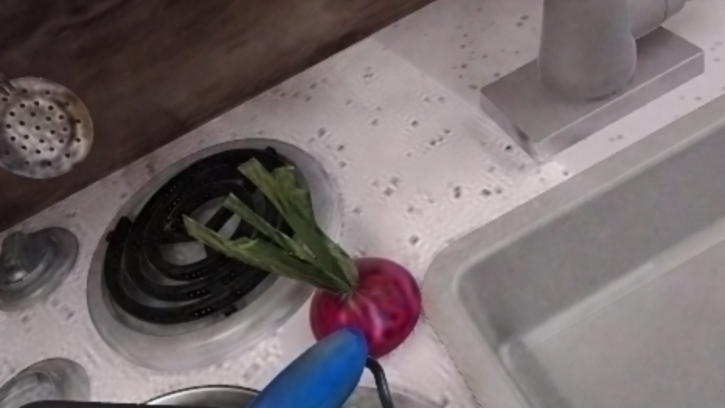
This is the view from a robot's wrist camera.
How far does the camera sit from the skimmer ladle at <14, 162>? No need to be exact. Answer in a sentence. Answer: The range from the camera to the skimmer ladle at <14, 162> is 27 cm.
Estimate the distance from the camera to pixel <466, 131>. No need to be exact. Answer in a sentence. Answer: The range from the camera to pixel <466, 131> is 30 cm.
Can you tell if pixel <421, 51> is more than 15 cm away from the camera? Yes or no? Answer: Yes
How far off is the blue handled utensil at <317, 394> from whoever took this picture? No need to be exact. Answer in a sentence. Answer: The blue handled utensil at <317, 394> is at a depth of 14 cm.
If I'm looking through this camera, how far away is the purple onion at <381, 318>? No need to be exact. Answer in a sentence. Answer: The photo places the purple onion at <381, 318> at a depth of 23 cm.
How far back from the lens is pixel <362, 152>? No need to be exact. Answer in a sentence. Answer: Pixel <362, 152> has a depth from the camera of 31 cm.
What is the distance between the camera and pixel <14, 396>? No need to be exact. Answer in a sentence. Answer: Seen from the camera, pixel <14, 396> lies at a depth of 25 cm.
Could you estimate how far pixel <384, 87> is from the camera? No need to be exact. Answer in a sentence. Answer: Along the camera's viewing axis, pixel <384, 87> is 34 cm out.
